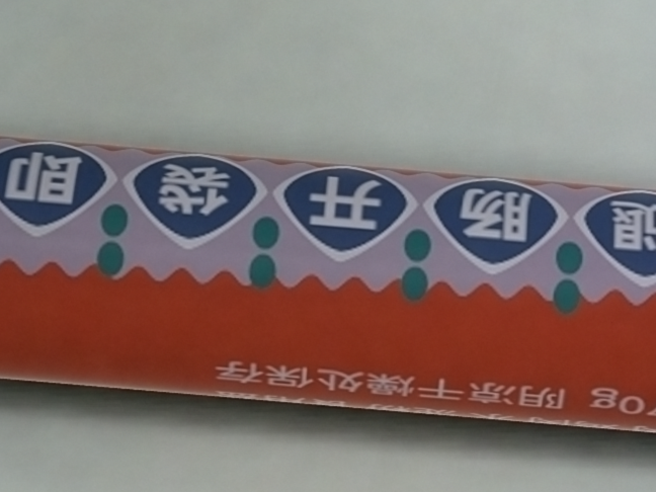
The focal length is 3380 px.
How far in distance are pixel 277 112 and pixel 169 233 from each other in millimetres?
49

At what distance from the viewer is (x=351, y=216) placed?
379mm

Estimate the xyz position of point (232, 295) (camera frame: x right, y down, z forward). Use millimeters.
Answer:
(-11, 5, 377)

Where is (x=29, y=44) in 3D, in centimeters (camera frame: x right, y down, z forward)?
(-3.8, -2.6, 42.8)

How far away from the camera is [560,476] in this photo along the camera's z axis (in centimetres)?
39.4

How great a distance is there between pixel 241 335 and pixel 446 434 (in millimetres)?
32

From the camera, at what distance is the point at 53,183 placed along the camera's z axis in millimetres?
380

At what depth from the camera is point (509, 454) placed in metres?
0.395

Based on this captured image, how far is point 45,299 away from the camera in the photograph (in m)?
0.378

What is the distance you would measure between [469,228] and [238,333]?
2.8 cm

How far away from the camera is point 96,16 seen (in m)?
0.431

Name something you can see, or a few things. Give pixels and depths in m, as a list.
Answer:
- red wrapped sausage stick [362, 261]: 0.377 m

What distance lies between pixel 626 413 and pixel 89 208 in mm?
65

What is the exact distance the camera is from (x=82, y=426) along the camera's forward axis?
0.395m

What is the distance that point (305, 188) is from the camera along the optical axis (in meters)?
0.382
